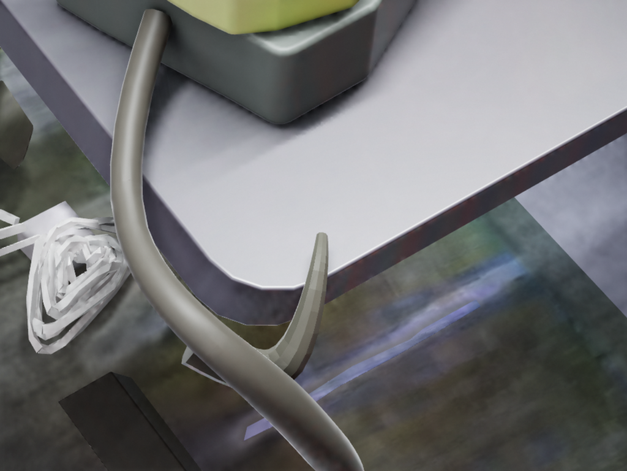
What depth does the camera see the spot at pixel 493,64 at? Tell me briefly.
The depth of the spot at pixel 493,64 is 0.43 m.
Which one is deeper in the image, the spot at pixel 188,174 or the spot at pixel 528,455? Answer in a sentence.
In this photo, of the spot at pixel 528,455 and the spot at pixel 188,174, the more distant one is the spot at pixel 528,455.
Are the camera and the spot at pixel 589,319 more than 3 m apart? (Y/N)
N.
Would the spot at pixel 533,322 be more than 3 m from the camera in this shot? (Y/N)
N.
